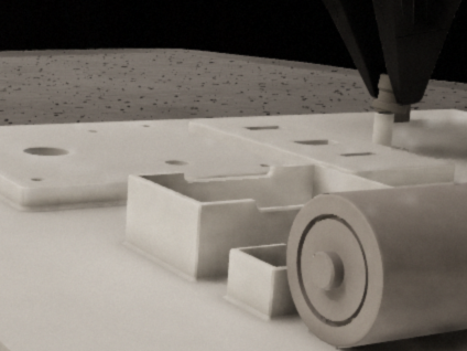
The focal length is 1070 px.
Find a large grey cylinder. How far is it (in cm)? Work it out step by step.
Pixel: (338, 273)
Opposite edges: (398, 187), (410, 337)
Span in the image = √((410 − 398)² + (337 − 187)²) = 150 px
Physical span ≈ 3.2 cm
Depth = focal length × physical span / span in the image = 1070 × 3.2 / 150 = 22.8 cm
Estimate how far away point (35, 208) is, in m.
0.342
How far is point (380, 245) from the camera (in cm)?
21.7
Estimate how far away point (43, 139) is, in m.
0.425
